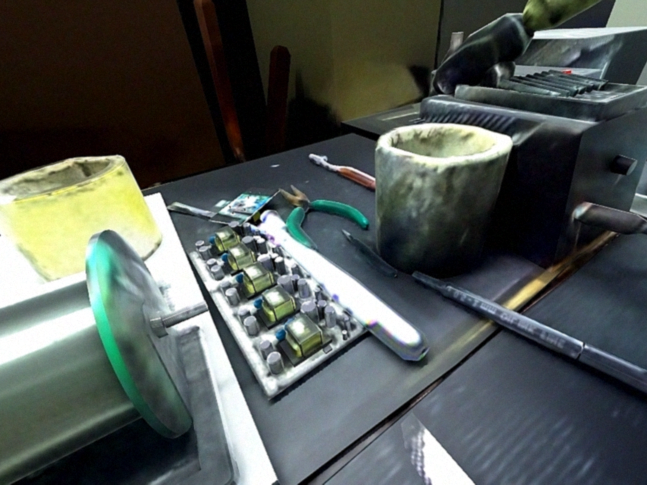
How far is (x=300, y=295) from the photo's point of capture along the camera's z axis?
214 mm

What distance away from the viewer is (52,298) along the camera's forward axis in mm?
111

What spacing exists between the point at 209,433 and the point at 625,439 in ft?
0.621

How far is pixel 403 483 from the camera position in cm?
12.7

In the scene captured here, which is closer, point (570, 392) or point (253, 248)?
point (570, 392)

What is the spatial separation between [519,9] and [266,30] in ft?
2.215

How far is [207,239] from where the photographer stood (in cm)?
29.8

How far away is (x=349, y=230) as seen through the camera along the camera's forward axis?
287 millimetres

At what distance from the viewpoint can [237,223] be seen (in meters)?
0.283

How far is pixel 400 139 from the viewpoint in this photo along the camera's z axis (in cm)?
23.1

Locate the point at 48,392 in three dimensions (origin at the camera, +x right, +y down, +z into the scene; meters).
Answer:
(-0.087, 0.048, 0.100)

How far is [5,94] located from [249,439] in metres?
0.950

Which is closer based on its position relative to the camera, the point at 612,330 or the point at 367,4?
the point at 612,330

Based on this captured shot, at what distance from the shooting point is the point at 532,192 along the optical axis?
20.6cm

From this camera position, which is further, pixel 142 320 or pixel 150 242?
pixel 150 242

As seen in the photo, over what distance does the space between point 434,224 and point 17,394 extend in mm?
204

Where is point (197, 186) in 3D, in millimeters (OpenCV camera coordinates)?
(-167, -75, 406)
